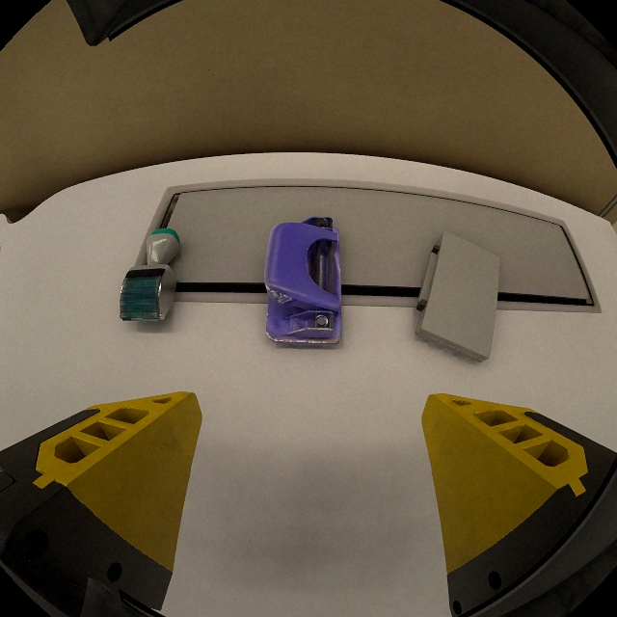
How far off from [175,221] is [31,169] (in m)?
0.370

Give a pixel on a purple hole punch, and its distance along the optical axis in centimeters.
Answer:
[309,305], 16.6 centimeters

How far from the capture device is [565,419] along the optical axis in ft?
0.502

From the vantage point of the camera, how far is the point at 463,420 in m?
0.065

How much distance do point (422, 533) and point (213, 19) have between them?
44.7 cm

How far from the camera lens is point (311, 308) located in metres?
0.170

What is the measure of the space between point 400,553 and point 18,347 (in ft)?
1.291

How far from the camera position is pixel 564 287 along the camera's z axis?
0.204 meters

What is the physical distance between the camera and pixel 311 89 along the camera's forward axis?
224 millimetres

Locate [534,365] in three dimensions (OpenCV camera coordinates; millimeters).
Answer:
(190, 48, 175)

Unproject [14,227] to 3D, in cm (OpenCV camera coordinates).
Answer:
(-48.4, -13.4, 25.5)

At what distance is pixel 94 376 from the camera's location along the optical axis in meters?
0.171

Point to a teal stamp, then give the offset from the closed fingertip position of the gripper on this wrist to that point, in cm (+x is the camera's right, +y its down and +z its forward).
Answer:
[147, 283], offset (-11.6, -5.3, 8.1)

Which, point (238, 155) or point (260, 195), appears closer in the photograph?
point (260, 195)

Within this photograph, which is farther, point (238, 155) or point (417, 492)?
point (238, 155)

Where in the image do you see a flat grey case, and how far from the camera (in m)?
(468, 316), 0.176 m

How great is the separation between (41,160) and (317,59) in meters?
0.432

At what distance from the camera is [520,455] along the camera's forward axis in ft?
0.136

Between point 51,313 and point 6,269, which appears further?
point 6,269

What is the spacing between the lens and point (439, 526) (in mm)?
131
